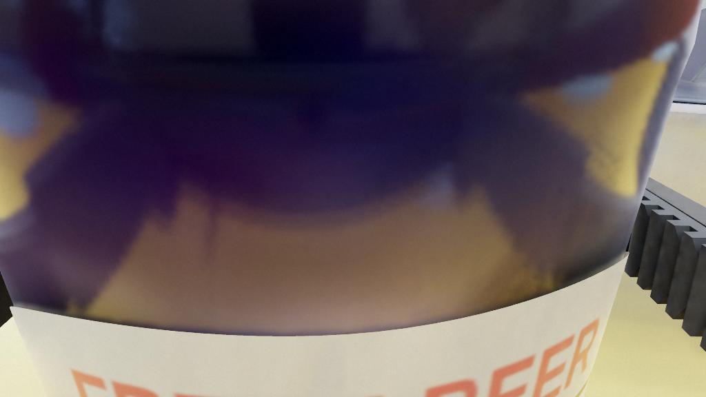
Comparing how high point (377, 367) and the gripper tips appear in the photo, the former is lower.
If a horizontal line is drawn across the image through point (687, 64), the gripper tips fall below it.
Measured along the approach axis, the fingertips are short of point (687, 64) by 9.3 cm.
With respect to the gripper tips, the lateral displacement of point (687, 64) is 11.1 cm right.
